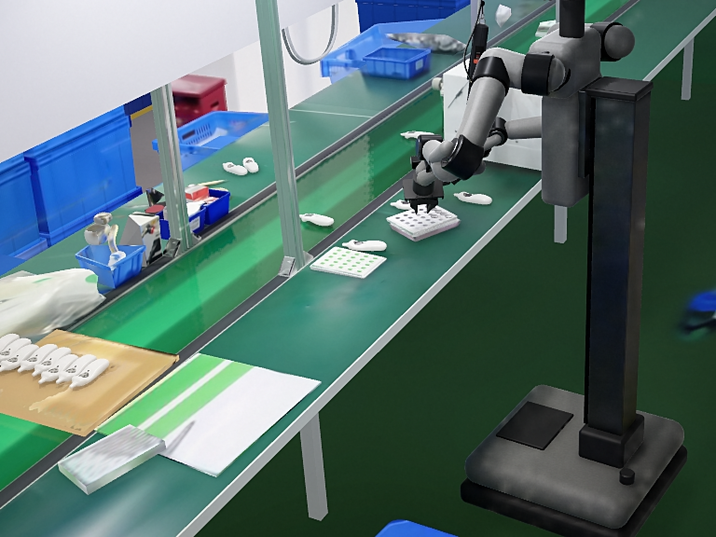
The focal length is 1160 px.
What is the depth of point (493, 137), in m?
3.184
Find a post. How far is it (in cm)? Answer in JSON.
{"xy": [276, 67], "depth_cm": 273.2}
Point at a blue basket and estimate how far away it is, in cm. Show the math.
Position in the image: (398, 63)
Edge pixels: (365, 62), (425, 65)
Size in pixels = √((425 - 365)² + (65 - 62)²) = 60 px
True size ≈ 23.1 cm
Distance = focal length × true size / size in pixels = 1160 × 23.1 / 60 = 446.6 cm
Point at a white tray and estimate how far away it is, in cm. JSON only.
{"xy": [422, 224], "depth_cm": 311.0}
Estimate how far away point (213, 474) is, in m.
2.193
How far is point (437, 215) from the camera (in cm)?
314.6
